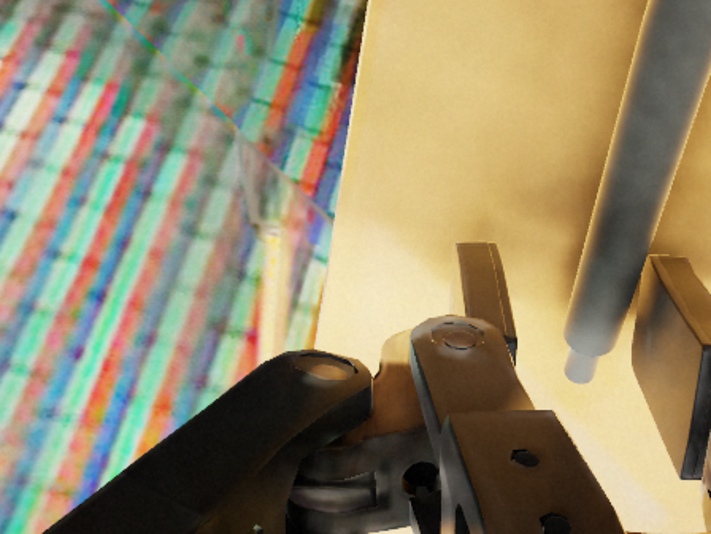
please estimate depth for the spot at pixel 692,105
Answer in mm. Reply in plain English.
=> The camera is 129 millimeters from the spot at pixel 692,105.
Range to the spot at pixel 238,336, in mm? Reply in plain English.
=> It's roughly 652 millimeters from the lens.
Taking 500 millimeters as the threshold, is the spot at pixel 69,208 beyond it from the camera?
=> yes
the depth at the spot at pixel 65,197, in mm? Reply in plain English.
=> About 703 millimeters.
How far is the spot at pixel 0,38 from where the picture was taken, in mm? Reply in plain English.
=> Around 786 millimeters.
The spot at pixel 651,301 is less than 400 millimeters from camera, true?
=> yes
